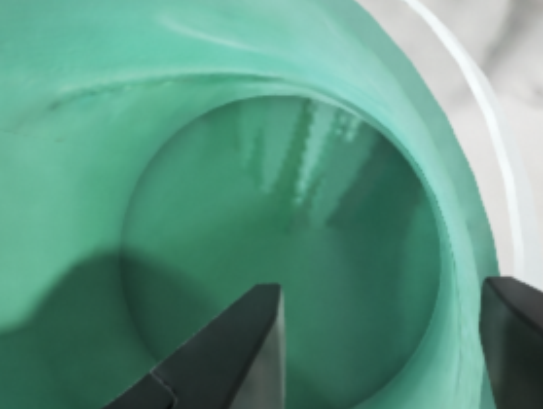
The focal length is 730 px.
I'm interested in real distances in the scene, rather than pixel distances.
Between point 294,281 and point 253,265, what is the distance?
0.83 inches

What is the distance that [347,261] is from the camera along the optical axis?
1.100ft

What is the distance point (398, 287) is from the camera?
33.0 centimetres

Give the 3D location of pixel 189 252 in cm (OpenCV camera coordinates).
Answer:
(-3.9, 2.3, 35.3)

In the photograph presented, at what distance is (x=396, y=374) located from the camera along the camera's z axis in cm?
33.0

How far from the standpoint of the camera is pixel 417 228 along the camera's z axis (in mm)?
328

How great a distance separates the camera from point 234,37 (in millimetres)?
240

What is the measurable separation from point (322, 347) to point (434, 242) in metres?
0.072

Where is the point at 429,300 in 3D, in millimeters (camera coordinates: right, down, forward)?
(72, 44, 327)

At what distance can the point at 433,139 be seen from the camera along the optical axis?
0.131 metres

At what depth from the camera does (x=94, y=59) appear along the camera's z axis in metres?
0.243

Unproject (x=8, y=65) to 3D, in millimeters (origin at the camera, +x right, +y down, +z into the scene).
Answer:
(-77, -40, 219)

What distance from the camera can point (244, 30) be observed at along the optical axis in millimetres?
225

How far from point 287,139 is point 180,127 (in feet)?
0.172

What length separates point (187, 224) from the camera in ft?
1.157

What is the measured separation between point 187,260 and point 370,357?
0.099m

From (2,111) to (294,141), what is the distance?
14.2cm
